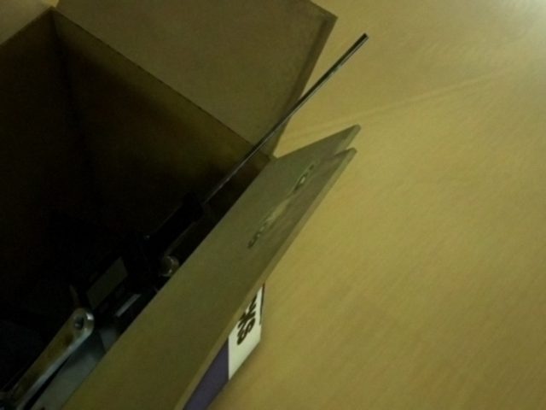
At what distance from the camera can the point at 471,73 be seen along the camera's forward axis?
71.0 cm

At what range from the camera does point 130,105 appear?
412 mm

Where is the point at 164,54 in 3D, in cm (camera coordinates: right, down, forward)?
(-5.8, -8.1, 37.1)

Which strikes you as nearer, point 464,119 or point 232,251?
point 232,251

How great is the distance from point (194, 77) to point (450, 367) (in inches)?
12.37

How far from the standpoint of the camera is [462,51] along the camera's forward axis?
72.6cm

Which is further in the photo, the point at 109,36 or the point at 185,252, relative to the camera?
the point at 185,252

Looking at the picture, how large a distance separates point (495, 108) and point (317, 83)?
41.1 centimetres

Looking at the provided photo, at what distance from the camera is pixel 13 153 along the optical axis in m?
0.430

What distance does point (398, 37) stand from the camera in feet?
2.401

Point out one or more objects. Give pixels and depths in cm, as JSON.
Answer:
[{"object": "callipers", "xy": [128, 278], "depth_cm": 38.2}, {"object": "silver spanner", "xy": [74, 333], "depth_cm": 39.7}]

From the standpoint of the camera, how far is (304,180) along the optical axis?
0.272 m

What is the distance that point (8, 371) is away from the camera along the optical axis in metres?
0.489

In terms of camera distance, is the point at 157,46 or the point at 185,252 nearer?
the point at 157,46

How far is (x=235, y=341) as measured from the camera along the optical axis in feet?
1.543

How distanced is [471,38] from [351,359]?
0.389 m

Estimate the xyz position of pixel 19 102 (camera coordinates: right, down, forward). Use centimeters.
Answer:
(-15.1, -6.1, 41.2)

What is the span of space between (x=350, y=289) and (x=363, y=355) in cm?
5.6
